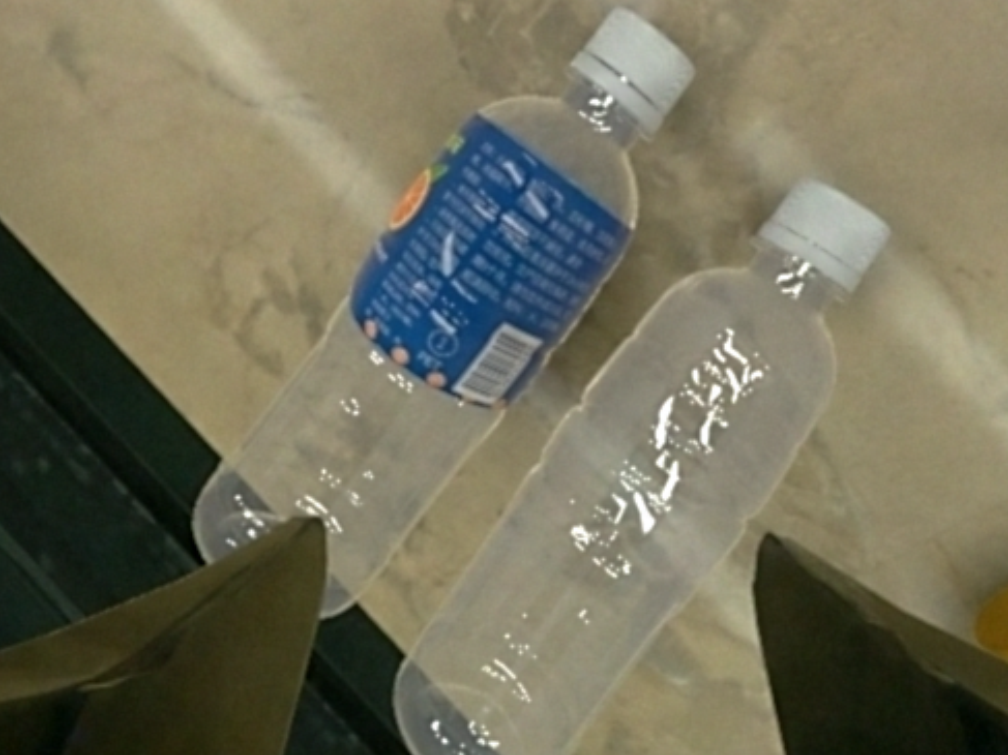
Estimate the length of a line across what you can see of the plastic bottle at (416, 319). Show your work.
Real size ~ 6.1 cm
Opposite edges: (356, 277), (523, 394)
Size in pixels = sqrt((523 - 356)**2 + (394 - 277)**2) = 204 px
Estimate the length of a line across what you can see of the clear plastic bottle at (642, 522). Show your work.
Real size ~ 6.1 cm
Opposite edges: (543, 448), (711, 574)
Size in pixels = sqrt((711 - 543)**2 + (574 - 448)**2) = 210 px
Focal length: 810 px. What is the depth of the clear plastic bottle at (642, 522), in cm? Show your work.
Depth = focal length * real size / size in pixels = 810 * 6.1 / 210 = 23.5 cm
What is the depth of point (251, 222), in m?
0.30
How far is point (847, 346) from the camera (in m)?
0.27
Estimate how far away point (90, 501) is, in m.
0.33
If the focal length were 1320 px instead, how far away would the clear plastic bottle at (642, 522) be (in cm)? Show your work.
Depth = focal length * real size / size in pixels = 1320 * 6.1 / 210 = 38.3 cm
